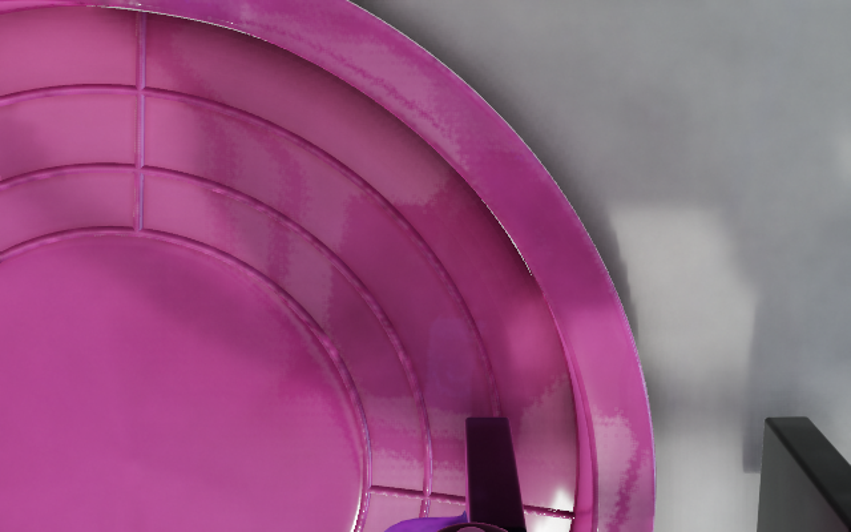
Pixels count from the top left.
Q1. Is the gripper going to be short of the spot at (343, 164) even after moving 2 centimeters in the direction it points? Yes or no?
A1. No

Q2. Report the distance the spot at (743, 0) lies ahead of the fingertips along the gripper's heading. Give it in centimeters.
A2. Approx. 1.1 centimeters

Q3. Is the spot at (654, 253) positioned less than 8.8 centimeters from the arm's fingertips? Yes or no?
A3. Yes

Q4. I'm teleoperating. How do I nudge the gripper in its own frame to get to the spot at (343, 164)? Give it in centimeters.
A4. Left by 4.8 centimeters / up by 4.9 centimeters / forward by 0.7 centimeters

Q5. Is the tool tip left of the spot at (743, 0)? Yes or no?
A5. Yes

